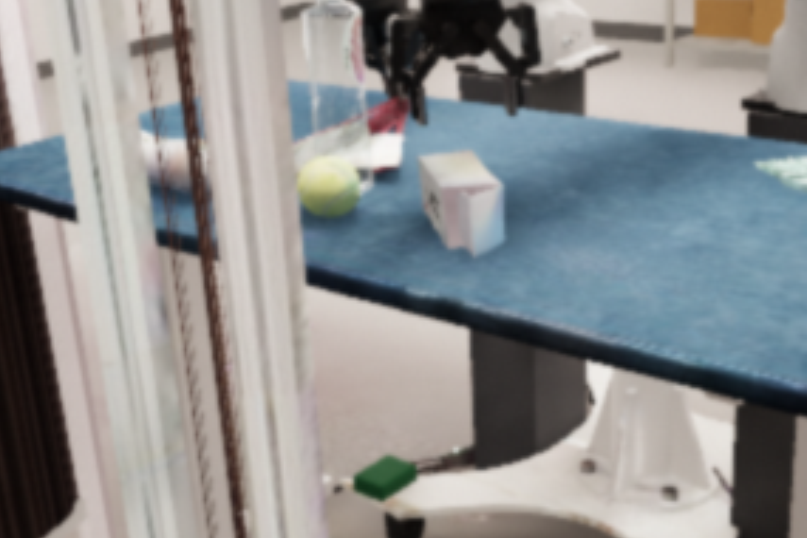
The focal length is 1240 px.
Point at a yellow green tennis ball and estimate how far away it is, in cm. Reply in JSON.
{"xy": [332, 179], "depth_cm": 126.5}
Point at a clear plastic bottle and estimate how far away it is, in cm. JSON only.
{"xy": [338, 86], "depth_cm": 131.9}
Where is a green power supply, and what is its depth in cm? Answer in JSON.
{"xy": [389, 477], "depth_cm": 195.5}
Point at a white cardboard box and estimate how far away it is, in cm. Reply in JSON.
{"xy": [477, 202], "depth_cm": 114.2}
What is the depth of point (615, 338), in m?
0.964
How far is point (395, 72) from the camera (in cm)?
115.6
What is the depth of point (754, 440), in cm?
173.8
